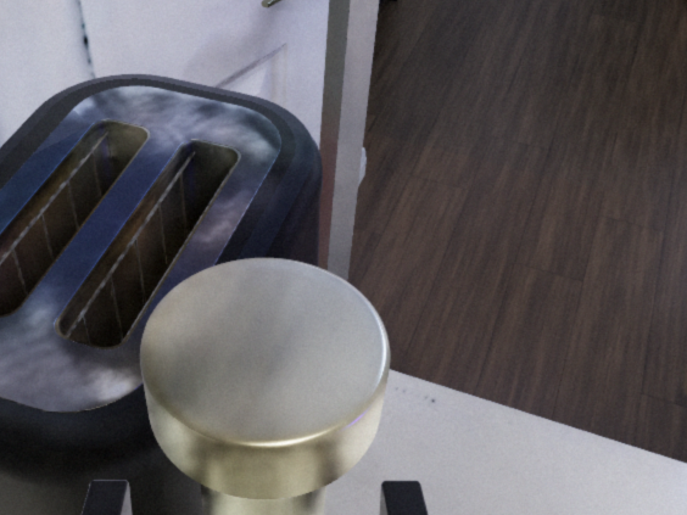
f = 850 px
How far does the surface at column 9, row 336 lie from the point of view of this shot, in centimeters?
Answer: 30.6 cm
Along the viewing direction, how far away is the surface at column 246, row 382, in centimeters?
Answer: 11.2 cm
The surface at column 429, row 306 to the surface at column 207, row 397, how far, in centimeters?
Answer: 176.9 cm
